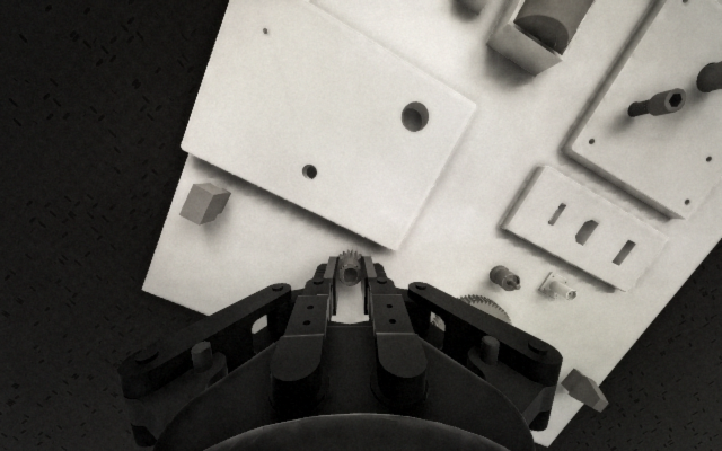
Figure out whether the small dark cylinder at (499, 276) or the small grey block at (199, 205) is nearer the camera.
the small grey block

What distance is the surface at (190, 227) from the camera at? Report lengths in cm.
~16.2 centimeters

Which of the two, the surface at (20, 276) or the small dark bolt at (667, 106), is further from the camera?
the surface at (20, 276)

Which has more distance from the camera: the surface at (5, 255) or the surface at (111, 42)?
the surface at (5, 255)

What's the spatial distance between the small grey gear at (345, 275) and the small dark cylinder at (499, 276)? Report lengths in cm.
~11.2 centimeters

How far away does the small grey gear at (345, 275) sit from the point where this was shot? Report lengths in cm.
~16.0 centimeters

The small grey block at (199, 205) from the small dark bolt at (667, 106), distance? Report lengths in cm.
~27.5 centimeters

